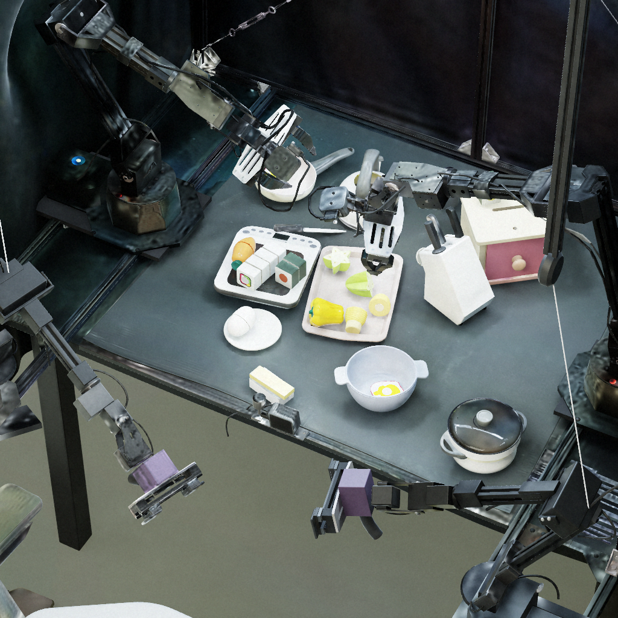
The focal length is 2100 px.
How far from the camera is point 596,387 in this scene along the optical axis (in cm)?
344.6

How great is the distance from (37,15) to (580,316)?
1092 mm

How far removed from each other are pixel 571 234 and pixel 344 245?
23.93 inches

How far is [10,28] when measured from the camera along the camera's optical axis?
3478 mm

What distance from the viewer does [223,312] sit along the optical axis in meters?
3.67

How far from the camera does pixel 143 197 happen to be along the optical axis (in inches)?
146.92

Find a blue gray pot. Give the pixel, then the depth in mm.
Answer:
[365,371], 3561 mm

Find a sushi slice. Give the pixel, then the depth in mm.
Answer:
(288, 272), 3642 mm

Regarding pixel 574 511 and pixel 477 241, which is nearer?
pixel 574 511

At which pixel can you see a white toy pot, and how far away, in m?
[468,457], 3.383 m

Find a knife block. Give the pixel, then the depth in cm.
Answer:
(461, 280), 360.5 cm

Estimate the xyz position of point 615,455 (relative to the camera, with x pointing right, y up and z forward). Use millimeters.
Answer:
(501, -241, 3446)

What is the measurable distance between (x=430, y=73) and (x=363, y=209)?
475 millimetres

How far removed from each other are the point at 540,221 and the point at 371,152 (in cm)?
33.7

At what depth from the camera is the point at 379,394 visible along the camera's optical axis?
3.51 m

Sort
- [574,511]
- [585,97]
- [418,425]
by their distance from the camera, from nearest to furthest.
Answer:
[574,511] < [418,425] < [585,97]

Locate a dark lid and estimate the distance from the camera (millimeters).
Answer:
[483, 428], 3389 millimeters

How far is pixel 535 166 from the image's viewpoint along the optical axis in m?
3.90

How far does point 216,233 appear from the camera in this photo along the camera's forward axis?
3.81 meters

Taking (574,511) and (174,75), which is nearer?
(574,511)

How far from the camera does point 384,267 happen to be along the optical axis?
3546mm

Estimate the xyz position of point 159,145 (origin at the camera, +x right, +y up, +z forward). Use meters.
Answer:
(-0.267, 0.290, 3.743)
